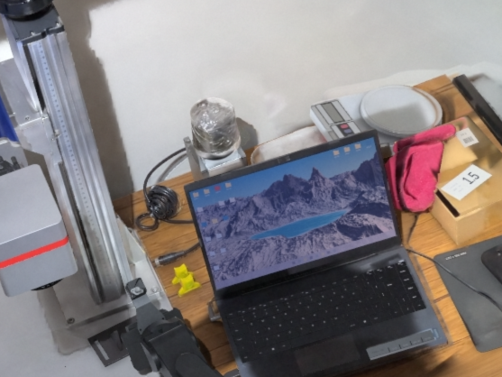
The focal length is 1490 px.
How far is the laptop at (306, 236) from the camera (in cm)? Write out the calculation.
True size ≈ 37.0 cm
Edges: (282, 155), (347, 374)
Size in pixels = √((347 − 282)² + (374 − 155)²) = 228 px
Distance from the camera = focal length × true size ÷ size in pixels = 1490 × 37.0 ÷ 228 = 241.8 cm
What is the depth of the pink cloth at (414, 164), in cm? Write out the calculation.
True size ≈ 14.6 cm
Edges: (401, 209), (425, 130)
Size in pixels = √((425 − 401)² + (209 − 130)²) = 83 px
Distance from the camera = focal length × true size ÷ size in pixels = 1490 × 14.6 ÷ 83 = 262.1 cm
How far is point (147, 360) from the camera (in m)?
2.342
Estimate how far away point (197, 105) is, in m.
2.452
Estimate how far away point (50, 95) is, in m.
2.158
